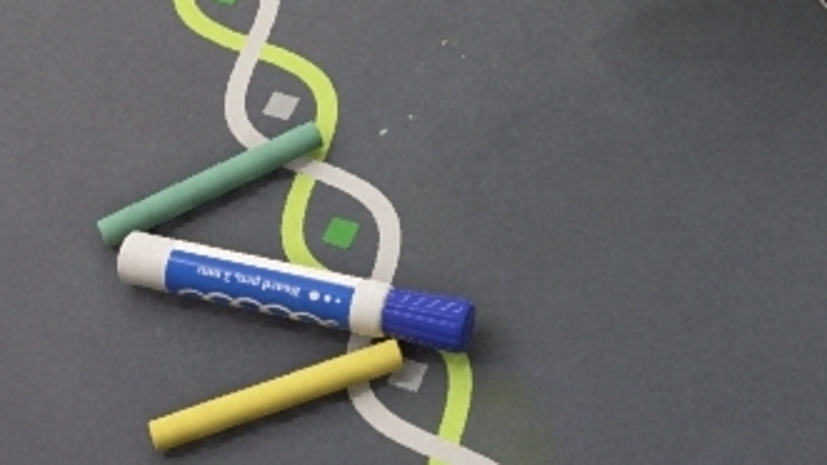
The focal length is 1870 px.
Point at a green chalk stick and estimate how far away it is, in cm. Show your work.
Location: (171, 208)
Endpoints: (102, 234), (319, 132)
Apparent size = sqrt((319 - 102)**2 + (234 - 132)**2) = 240 px
True size ~ 8.0 cm
Distance from the camera = focal length * true size / apparent size = 1870 * 8.0 / 240 = 62.3 cm
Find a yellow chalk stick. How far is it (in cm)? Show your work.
Location: (218, 418)
Endpoints: (152, 437), (401, 352)
Apparent size = sqrt((401 - 152)**2 + (437 - 352)**2) = 263 px
True size ~ 8.0 cm
Distance from the camera = focal length * true size / apparent size = 1870 * 8.0 / 263 = 56.9 cm
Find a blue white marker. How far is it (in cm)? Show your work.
Location: (171, 271)
Endpoints: (117, 255), (381, 310)
Apparent size = sqrt((381 - 117)**2 + (310 - 255)**2) = 270 px
True size ~ 9.0 cm
Distance from the camera = focal length * true size / apparent size = 1870 * 9.0 / 270 = 62.3 cm
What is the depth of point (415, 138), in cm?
64.4
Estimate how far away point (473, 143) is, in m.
0.641
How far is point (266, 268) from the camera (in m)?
0.597
